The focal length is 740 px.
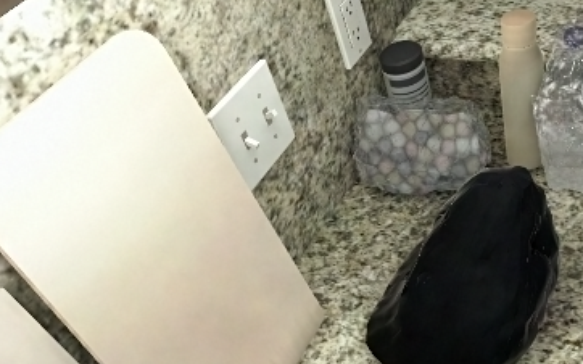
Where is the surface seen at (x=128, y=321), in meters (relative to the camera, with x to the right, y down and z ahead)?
(-0.145, 0.127, 0.712)

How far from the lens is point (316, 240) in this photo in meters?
1.031

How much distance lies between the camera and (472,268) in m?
0.762

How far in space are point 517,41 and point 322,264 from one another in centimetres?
38.2

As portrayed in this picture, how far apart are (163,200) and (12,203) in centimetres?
14.5

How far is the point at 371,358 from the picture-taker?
0.849 m

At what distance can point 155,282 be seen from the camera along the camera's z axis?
735mm

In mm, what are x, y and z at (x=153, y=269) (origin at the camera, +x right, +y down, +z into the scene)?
(-126, 83, 734)

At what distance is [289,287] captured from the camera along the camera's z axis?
0.870 metres

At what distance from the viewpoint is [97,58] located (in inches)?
27.36

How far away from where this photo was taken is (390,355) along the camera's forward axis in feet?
2.643

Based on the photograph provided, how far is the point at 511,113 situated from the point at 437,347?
1.147 feet

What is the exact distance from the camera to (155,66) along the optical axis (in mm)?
740
